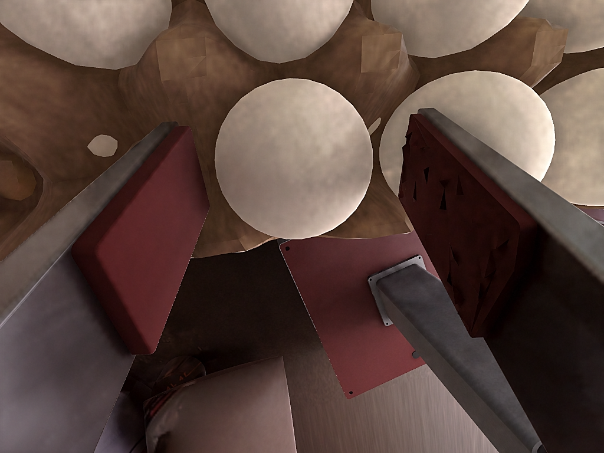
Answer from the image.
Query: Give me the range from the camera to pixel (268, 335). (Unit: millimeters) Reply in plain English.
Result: Approximately 1294 millimetres.
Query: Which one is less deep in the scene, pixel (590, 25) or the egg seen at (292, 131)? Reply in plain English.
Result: Going with the egg seen at (292, 131).
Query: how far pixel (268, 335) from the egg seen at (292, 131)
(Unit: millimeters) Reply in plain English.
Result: Roughly 1317 millimetres in a straight line.
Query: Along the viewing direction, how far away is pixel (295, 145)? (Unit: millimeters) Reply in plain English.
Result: Maybe 66 millimetres.
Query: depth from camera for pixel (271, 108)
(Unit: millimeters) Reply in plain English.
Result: Around 68 millimetres.
